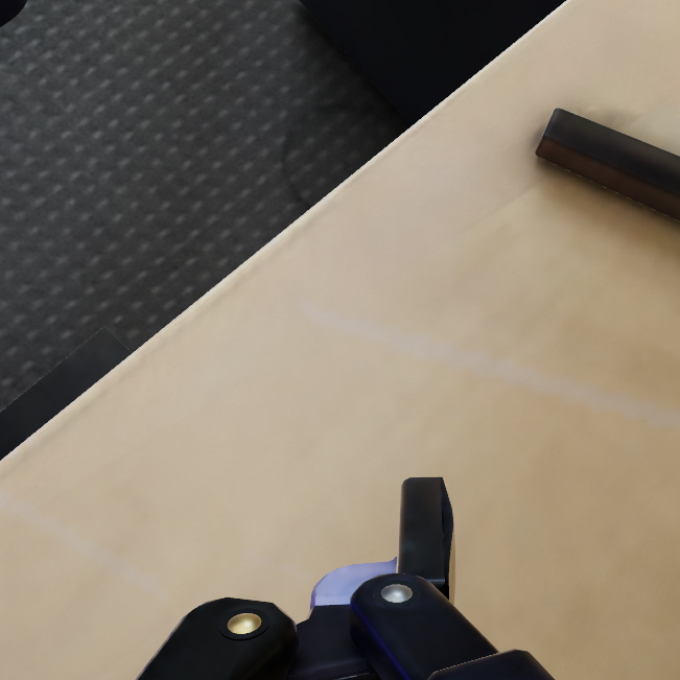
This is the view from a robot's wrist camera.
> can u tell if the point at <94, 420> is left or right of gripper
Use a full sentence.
Relative to the gripper, the point at <94, 420> is on the left.
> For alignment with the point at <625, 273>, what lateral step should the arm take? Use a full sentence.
Centering the tool tip on the point at <625, 273> calls for a sideways translation of 3.8 cm to the right.
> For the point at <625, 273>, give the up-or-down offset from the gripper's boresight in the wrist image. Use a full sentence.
In the wrist view, the vertical jog that puts the tool tip in line with the point at <625, 273> is 1.1 cm up.
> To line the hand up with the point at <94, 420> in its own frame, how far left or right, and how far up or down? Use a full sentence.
Aligning the claw with the point at <94, 420> in the tool frame takes 13.2 cm to the left and 2.6 cm down.
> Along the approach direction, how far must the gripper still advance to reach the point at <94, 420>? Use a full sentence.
Depth-wise, along the approach, the point at <94, 420> lies in front of the fingers by 11.8 cm.
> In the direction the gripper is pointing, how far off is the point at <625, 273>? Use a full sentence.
Along the tool axis, the point at <625, 273> sits beyond the tool tip by 16.8 cm.
